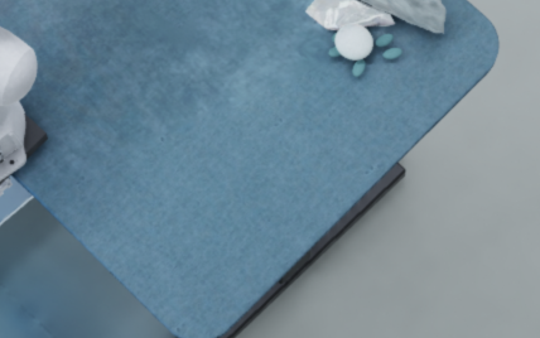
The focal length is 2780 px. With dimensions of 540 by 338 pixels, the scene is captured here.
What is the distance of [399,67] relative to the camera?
14.508 feet

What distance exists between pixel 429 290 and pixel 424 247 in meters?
0.08

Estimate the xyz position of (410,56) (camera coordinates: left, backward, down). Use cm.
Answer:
(-22.4, -442.8, -17.9)

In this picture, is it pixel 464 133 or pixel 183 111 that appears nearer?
pixel 183 111

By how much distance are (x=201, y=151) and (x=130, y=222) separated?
160 millimetres

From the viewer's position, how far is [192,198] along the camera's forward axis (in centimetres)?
435.5

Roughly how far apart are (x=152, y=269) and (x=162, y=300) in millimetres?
54

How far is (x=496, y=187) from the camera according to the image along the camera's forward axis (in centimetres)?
513.6

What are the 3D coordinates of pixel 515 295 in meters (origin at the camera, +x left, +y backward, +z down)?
(-0.445, -5.065, 0.230)

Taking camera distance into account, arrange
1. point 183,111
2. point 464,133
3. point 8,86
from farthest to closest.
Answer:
point 464,133 > point 183,111 > point 8,86

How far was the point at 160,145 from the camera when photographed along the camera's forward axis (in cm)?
438.5

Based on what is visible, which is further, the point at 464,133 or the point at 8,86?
the point at 464,133

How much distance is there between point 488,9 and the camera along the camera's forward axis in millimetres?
5256

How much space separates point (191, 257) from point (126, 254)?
100 millimetres

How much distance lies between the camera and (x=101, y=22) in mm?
4459

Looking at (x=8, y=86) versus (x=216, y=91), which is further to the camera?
(x=216, y=91)

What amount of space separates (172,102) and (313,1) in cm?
28.2

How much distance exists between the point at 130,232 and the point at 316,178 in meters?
0.30

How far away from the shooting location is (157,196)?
4357 millimetres

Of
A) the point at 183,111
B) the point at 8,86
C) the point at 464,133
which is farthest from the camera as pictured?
the point at 464,133

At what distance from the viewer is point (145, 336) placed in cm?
505.3

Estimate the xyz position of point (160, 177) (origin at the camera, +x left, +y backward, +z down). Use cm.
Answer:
(17.1, -436.8, 1.3)

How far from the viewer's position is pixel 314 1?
4.46 m
